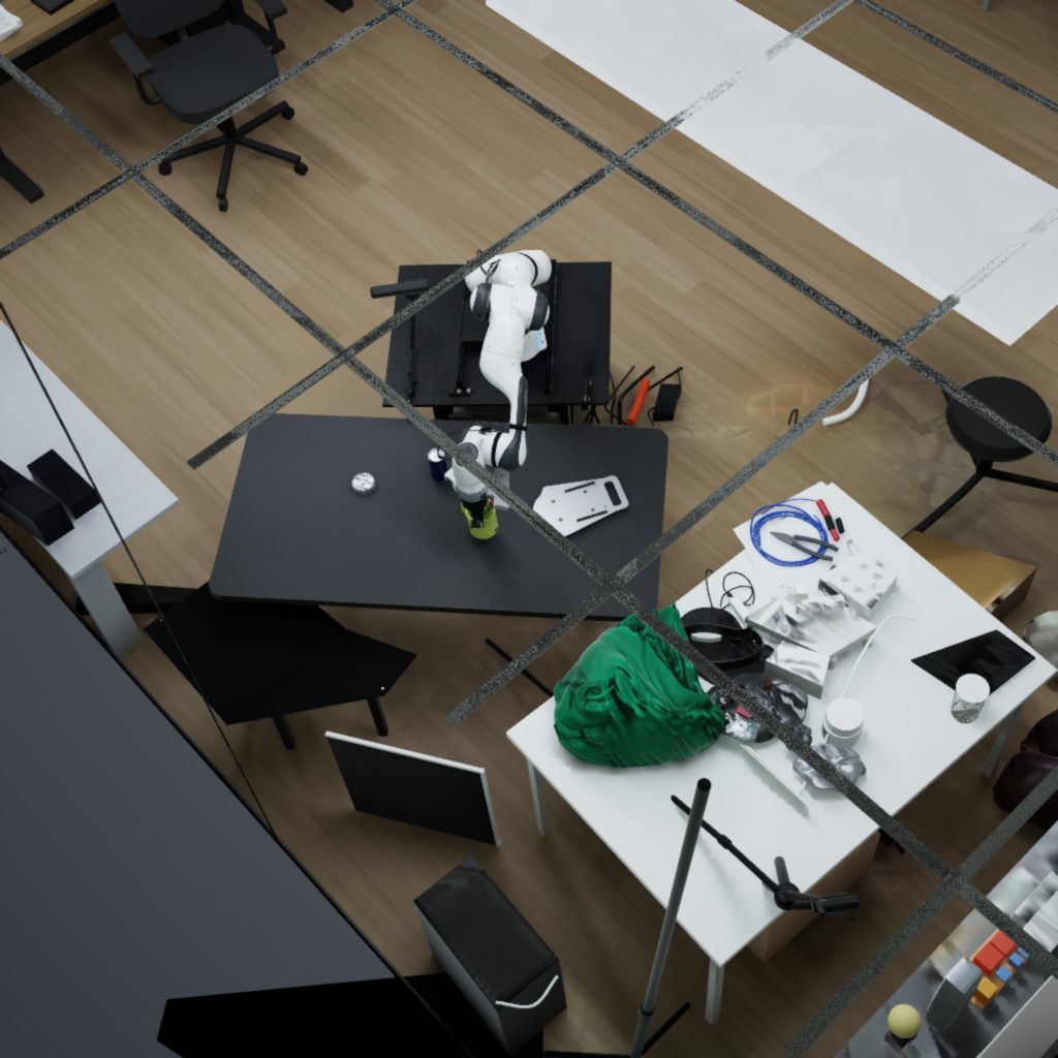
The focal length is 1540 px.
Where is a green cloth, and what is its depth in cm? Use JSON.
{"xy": [640, 707], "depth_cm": 397.6}
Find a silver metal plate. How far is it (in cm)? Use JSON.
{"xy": [574, 517], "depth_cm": 455.3}
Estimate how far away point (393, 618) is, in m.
5.244
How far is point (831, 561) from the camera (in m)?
4.454
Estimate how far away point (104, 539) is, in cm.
480.9
